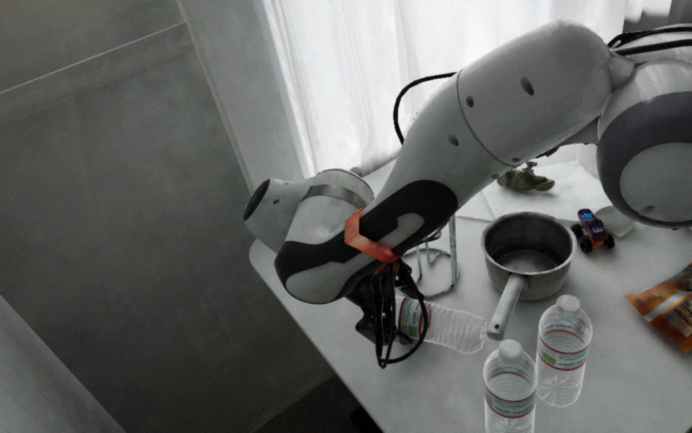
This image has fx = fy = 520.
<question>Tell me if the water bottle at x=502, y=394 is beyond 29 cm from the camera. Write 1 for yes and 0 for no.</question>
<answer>1</answer>
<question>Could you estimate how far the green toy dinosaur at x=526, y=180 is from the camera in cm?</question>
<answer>105.1 cm</answer>
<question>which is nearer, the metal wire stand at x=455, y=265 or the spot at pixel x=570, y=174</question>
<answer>The metal wire stand at x=455, y=265</answer>
